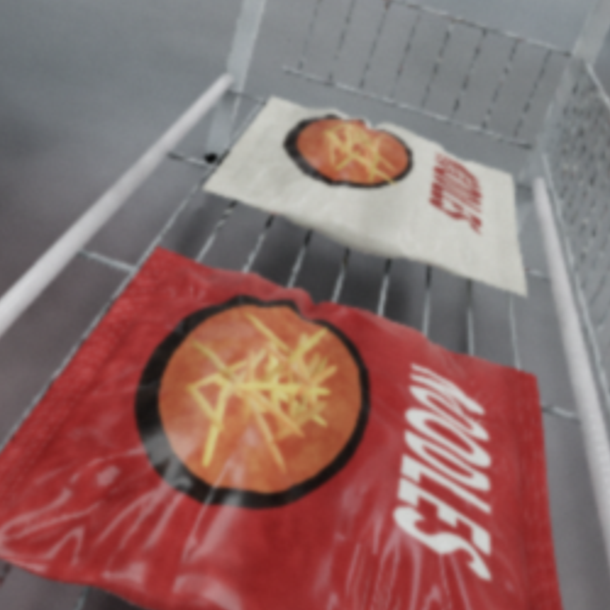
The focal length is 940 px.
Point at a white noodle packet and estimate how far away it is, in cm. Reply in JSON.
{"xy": [320, 179], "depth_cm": 52.4}
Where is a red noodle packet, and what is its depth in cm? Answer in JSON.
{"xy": [218, 513], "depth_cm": 26.9}
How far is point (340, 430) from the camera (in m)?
0.314
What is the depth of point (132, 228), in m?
0.638
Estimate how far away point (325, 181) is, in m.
0.522
